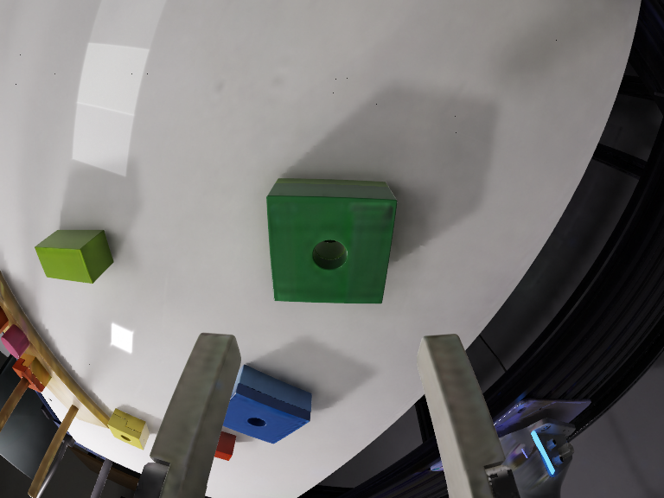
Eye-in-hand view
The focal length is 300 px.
Say the depth of the surface at (551, 68).
a) 121mm b) 59mm c) 14mm d) 29mm
a)
Say the depth of the light green block at (86, 247).
a) 151mm b) 80mm
a)
Say the depth of the pink cylinder block at (20, 344).
a) 349mm b) 199mm
b)
Say the depth of the dark green square block at (299, 232).
a) 85mm b) 139mm
b)
